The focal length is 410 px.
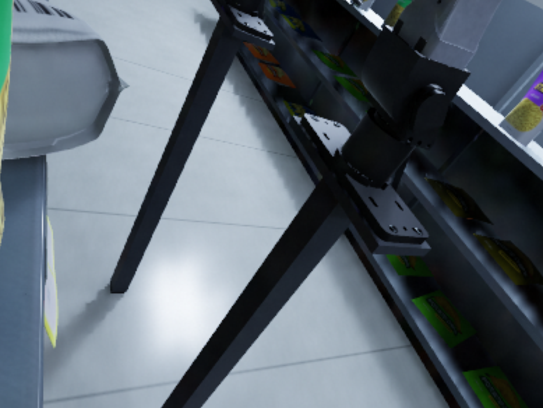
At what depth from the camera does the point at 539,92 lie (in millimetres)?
1334

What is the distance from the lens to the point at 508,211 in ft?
5.43

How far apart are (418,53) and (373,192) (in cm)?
14.5

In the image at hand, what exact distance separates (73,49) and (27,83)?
1.25 inches

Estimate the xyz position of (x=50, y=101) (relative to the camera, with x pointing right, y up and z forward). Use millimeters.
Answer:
(-129, 61, 242)

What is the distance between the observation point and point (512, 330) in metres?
1.60

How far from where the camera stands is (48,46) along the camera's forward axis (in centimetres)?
22.5

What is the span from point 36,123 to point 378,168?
0.30 metres

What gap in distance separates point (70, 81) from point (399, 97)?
0.26 metres

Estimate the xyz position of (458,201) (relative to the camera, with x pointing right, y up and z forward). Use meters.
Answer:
(0.728, 0.010, 1.561)

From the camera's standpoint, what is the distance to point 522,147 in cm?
134.9

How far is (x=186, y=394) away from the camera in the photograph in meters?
0.71

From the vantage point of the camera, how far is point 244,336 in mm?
602

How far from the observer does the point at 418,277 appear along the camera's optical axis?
184.6 centimetres

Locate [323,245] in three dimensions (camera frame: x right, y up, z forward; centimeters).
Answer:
(6.4, -5.0, 49.8)

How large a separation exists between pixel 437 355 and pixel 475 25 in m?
1.44

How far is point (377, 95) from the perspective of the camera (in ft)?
1.26
